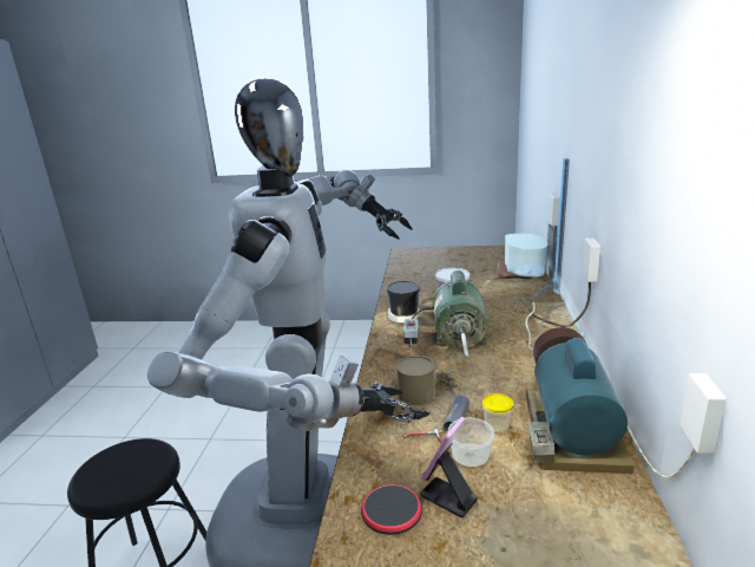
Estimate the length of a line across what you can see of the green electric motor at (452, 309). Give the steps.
Actual span ≈ 15.8 cm
Edge pixels: (434, 311), (483, 307)
Span in the image = sqrt((483 - 434)^2 + (311 - 307)^2) = 49 px
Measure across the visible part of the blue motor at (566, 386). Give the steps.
Actual span ≈ 27.7 cm
Edge pixels: (547, 348), (599, 453)
Span in the image = sqrt((599 - 547)^2 + (453 - 348)^2) = 117 px
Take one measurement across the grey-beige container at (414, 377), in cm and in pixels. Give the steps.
Actual span ≈ 14.0 cm
Edge pixels: (414, 355), (416, 405)
Span in the image = sqrt((416 - 414)^2 + (405 - 355)^2) = 50 px
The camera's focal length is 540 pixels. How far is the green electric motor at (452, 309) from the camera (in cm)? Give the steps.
Depth = focal length * actual span / span in the image = 540 * 15.8 / 49 = 174.1 cm
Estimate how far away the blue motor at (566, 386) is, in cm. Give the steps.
Depth = focal length * actual span / span in the image = 540 * 27.7 / 117 = 127.8 cm
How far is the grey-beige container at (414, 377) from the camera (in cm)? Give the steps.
Depth = focal length * actual span / span in the image = 540 * 14.0 / 50 = 151.2 cm
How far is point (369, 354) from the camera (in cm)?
178.1
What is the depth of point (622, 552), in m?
1.034
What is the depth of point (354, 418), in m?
1.470
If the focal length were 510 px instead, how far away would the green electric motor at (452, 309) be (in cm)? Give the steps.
Depth = focal length * actual span / span in the image = 510 * 15.8 / 49 = 164.4 cm
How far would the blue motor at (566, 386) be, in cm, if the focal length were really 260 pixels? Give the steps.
Depth = focal length * actual span / span in the image = 260 * 27.7 / 117 = 61.6 cm
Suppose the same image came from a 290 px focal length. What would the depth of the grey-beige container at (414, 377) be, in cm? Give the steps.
Depth = focal length * actual span / span in the image = 290 * 14.0 / 50 = 81.2 cm
